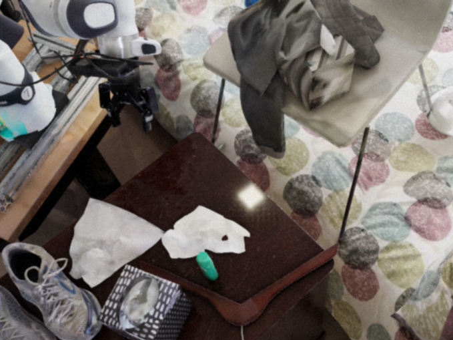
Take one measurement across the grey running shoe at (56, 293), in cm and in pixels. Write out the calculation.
Physical span ≈ 24.9 cm
Edge pixels: (19, 242), (90, 339)
Apparent span = √((90 − 19)² + (339 − 242)²) = 120 px
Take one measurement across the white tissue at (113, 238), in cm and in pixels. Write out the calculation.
Physical span ≈ 18.6 cm
Edge pixels: (90, 285), (128, 211)
Apparent span = √((128 − 90)² + (285 − 211)²) = 83 px
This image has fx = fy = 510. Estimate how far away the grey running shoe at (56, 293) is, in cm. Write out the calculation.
Distance from the camera = focal length × physical span / apparent span = 510 × 24.9 / 120 = 105.8 cm
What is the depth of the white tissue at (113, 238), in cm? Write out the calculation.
Distance from the camera = focal length × physical span / apparent span = 510 × 18.6 / 83 = 114.3 cm
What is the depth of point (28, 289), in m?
1.02
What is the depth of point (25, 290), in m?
1.03
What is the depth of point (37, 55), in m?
1.46
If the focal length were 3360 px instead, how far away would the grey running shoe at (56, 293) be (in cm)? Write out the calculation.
Distance from the camera = focal length × physical span / apparent span = 3360 × 24.9 / 120 = 697.2 cm
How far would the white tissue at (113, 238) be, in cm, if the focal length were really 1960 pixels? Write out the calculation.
Distance from the camera = focal length × physical span / apparent span = 1960 × 18.6 / 83 = 439.2 cm
